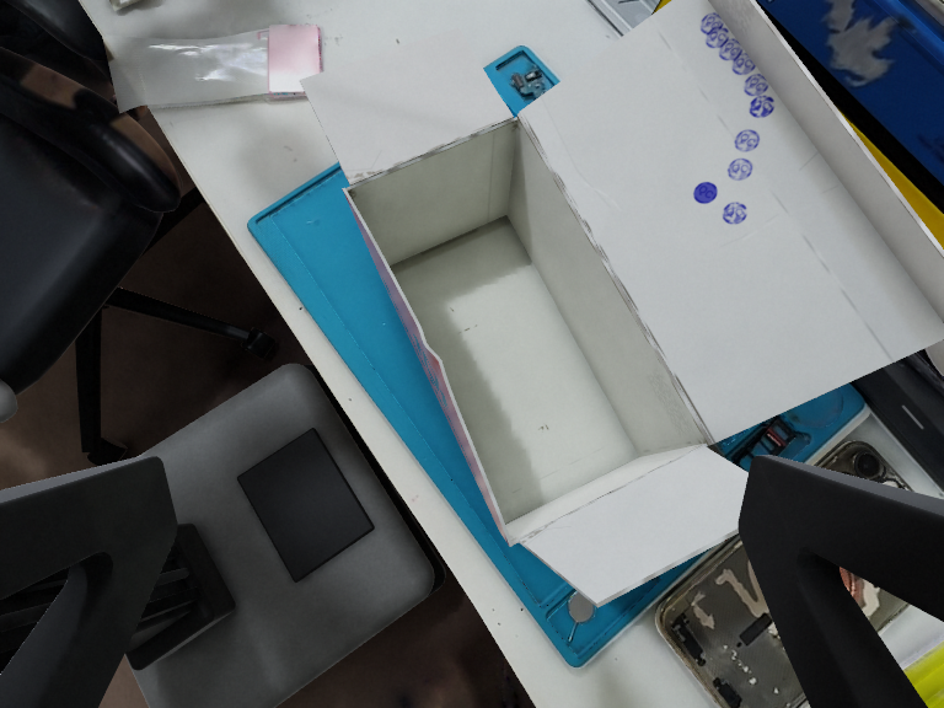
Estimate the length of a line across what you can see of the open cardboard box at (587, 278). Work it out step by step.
Real size ~ 18.4 cm
Opposite edges: (419, 357), (867, 148)
Size in the image = sqrt((867 - 419)**2 + (357 - 148)**2) = 494 px
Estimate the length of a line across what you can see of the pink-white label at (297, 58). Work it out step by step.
Real size ~ 3.5 cm
Opposite edges: (269, 58), (319, 58)
Size in the image = 319 - 269 = 50 px
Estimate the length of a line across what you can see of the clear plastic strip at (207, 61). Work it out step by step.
Real size ~ 11.2 cm
Opposite edges: (110, 73), (268, 55)
Size in the image = sqrt((268 - 110)**2 + (73 - 55)**2) = 159 px
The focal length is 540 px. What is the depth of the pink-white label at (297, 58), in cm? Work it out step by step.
Depth = focal length * real size / size in the image = 540 * 3.5 / 50 = 37.8 cm
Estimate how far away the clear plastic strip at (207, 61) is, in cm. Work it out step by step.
Depth = focal length * real size / size in the image = 540 * 11.2 / 159 = 38.0 cm
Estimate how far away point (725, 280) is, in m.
0.220
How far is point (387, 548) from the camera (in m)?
0.872
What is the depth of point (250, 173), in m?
0.363
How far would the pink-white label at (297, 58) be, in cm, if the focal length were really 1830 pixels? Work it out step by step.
Depth = focal length * real size / size in the image = 1830 * 3.5 / 50 = 128.1 cm
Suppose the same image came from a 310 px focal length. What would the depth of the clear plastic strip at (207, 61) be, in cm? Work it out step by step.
Depth = focal length * real size / size in the image = 310 * 11.2 / 159 = 21.8 cm
